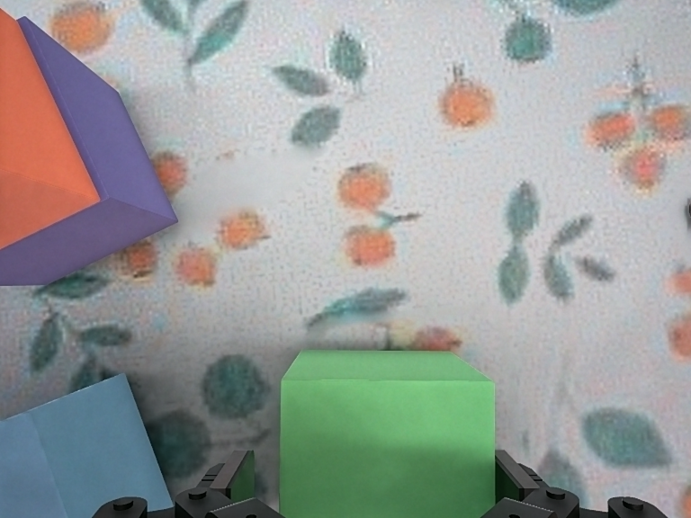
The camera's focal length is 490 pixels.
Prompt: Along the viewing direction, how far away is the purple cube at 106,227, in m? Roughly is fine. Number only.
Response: 0.19

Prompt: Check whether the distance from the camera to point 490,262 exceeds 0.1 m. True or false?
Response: true

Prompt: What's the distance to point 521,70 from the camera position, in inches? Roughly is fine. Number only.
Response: 9

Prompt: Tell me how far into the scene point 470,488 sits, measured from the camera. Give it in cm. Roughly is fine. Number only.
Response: 16

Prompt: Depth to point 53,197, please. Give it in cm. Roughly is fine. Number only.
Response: 15

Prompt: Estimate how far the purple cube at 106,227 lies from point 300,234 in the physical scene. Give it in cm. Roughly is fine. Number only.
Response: 8

